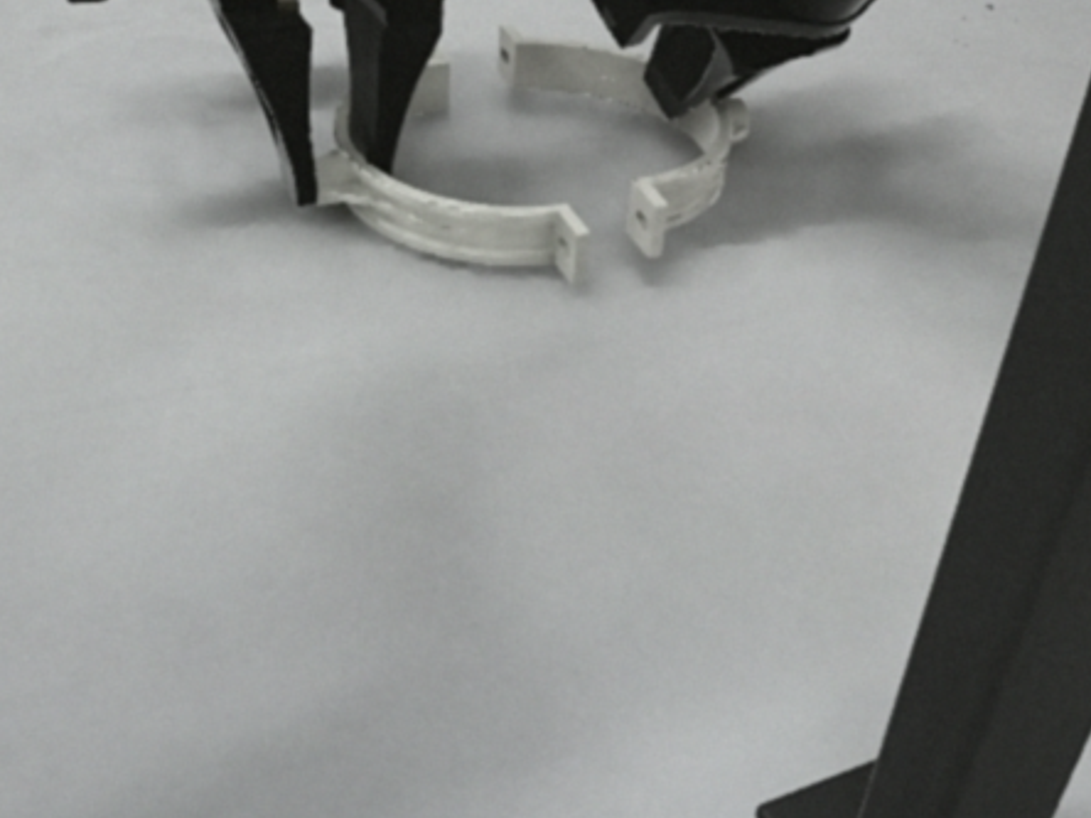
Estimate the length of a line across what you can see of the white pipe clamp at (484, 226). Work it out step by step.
Physical size ≈ 10.0 cm
Opposite edges: (333, 149), (585, 277)
Size in pixels = √((585 − 333)² + (277 − 149)²) = 283 px
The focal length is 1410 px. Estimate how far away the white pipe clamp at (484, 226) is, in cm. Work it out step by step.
Depth = focal length × physical size / size in pixels = 1410 × 10.0 / 283 = 49.8 cm
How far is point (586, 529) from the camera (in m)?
0.382
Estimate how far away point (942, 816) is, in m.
0.269
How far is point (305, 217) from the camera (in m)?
0.487
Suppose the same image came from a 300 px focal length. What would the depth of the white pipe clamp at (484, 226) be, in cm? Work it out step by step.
Depth = focal length × physical size / size in pixels = 300 × 10.0 / 283 = 10.6 cm
